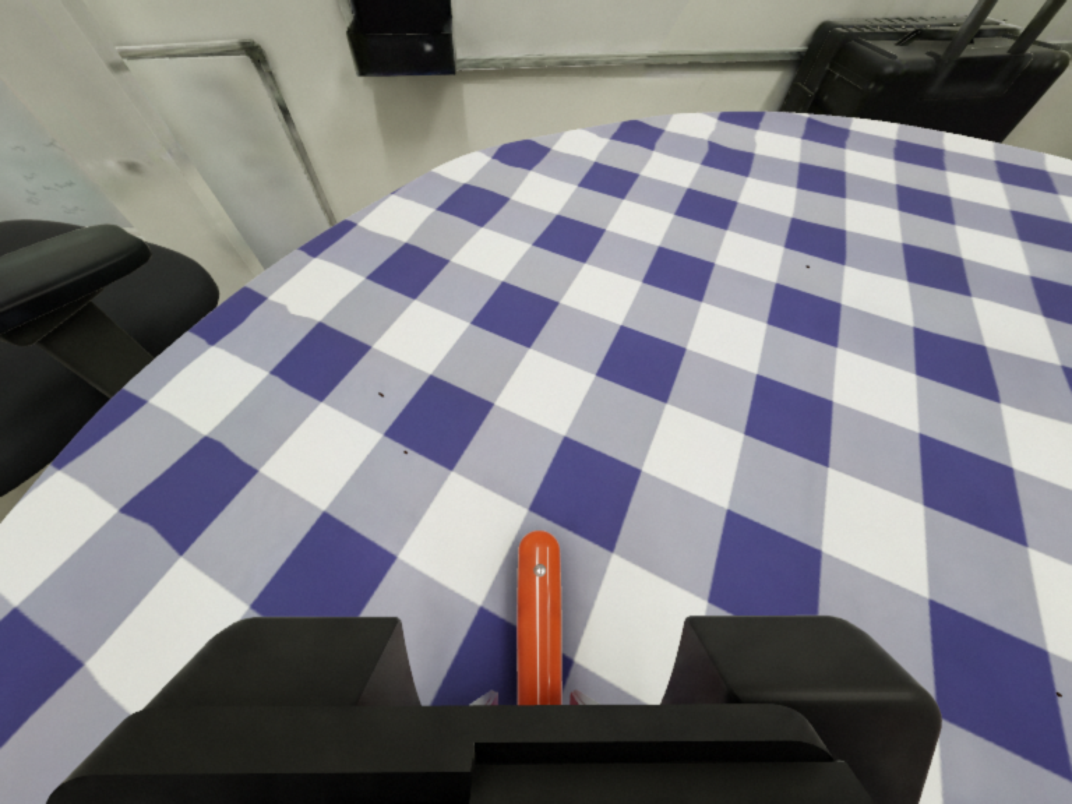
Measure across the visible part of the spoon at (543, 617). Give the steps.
Actual span ≈ 1.7 cm
Opposite edges: (516, 618), (560, 617)
Span in pixels = √((560 − 516)² + (618 − 617)²) = 44 px
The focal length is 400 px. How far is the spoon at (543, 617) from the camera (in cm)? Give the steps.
Depth = focal length × actual span / span in pixels = 400 × 1.7 / 44 = 15.5 cm
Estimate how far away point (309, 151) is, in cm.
107.0
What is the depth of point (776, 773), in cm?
3.0
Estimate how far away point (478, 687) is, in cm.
14.8
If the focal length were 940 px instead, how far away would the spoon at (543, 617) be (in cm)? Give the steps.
Depth = focal length × actual span / span in pixels = 940 × 1.7 / 44 = 36.3 cm
